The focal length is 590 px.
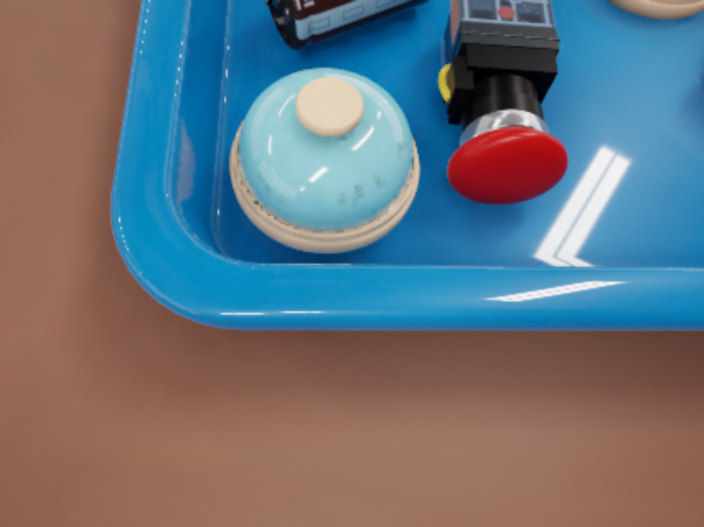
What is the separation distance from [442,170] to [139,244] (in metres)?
0.113

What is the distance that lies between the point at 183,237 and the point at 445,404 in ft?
0.318

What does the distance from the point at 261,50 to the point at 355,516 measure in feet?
0.577

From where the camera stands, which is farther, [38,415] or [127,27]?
[127,27]

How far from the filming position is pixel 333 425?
7.26 inches

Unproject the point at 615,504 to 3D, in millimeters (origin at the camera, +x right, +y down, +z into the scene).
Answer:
(81, 74, 181)

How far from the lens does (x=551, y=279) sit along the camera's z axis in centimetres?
16.7

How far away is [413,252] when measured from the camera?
0.205m

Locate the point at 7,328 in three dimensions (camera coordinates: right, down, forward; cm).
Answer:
(-11.2, 2.1, 18.8)

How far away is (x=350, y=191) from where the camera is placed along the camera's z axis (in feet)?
0.594

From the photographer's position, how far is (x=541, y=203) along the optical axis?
217mm

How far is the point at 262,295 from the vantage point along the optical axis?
0.159m

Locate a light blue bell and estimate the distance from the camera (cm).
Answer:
(310, 190), 18.0 cm

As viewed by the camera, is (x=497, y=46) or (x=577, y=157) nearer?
(x=497, y=46)

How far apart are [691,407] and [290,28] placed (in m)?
0.195

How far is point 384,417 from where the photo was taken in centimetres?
18.6

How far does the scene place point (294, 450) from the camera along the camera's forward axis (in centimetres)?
18.1

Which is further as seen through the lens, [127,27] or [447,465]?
[127,27]
